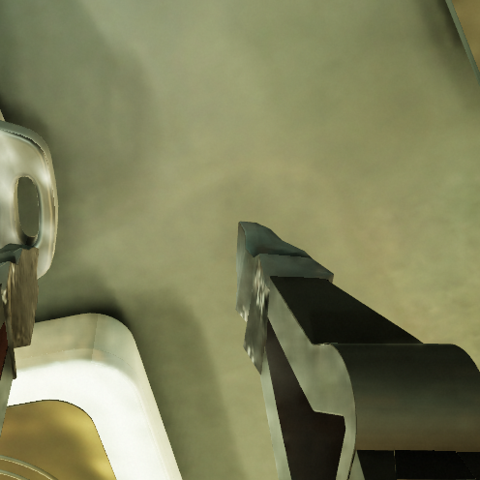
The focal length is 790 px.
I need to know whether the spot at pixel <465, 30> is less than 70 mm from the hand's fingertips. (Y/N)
N
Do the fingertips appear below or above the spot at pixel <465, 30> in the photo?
below
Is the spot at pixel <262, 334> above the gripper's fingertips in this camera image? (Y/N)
N
